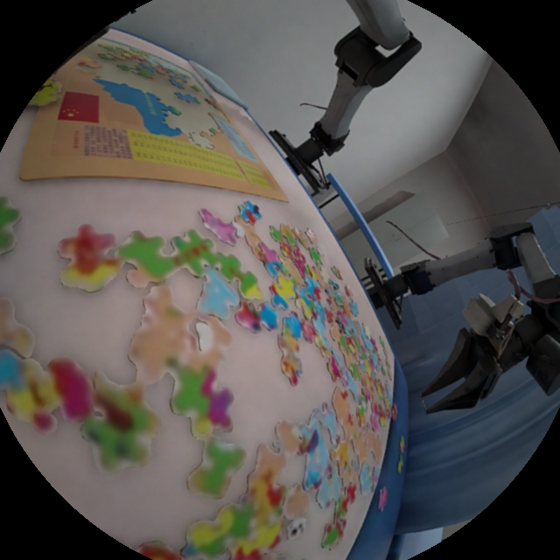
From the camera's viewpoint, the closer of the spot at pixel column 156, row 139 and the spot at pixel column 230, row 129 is the spot at pixel column 156, row 139.
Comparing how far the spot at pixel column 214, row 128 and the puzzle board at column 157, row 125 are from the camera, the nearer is the puzzle board at column 157, row 125.
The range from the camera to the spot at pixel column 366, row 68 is 7.4 in.
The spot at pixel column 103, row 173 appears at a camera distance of 3.0 in.
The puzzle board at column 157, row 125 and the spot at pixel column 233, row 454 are 9.3 in apart.
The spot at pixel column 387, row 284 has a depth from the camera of 21.8 in.
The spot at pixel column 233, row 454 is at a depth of 2.7 in.
